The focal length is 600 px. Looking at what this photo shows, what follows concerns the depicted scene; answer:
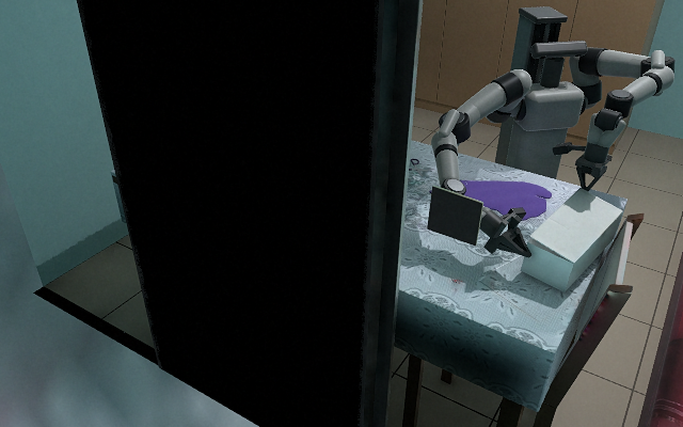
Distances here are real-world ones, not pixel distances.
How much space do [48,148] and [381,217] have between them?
172.8 centimetres

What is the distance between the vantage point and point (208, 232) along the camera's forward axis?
5.465 feet

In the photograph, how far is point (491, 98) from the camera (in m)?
1.772

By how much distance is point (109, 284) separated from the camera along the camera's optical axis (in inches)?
104.41

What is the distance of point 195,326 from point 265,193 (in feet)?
2.298

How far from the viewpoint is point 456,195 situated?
1.235m

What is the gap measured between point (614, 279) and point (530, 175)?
658 mm

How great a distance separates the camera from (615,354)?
7.631 ft

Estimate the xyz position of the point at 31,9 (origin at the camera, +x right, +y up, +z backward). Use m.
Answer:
(-1.152, 0.759, -2.222)

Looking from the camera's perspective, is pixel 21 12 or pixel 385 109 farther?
pixel 21 12

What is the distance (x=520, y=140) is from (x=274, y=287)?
970 mm

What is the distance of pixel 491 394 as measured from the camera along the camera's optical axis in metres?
2.160

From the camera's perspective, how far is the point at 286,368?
5.820ft

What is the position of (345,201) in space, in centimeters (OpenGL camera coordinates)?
(0.8, 2.7, -132.9)

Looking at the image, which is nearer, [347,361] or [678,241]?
[347,361]

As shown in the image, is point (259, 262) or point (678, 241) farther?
point (678, 241)

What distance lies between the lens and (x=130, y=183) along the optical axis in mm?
1763
